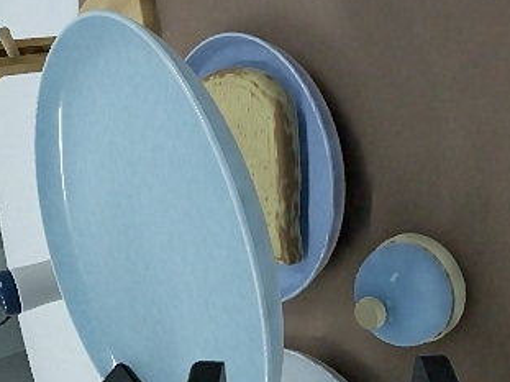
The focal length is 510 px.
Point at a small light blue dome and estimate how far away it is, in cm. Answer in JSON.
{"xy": [409, 307], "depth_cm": 25.9}
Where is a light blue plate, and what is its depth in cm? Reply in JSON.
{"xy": [128, 118], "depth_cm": 18.4}
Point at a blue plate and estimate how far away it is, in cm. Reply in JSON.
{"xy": [315, 235], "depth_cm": 34.3}
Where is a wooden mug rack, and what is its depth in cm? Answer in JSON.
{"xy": [5, 58], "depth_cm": 42.1}
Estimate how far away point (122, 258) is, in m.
0.22
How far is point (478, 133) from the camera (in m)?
0.25
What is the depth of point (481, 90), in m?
0.24
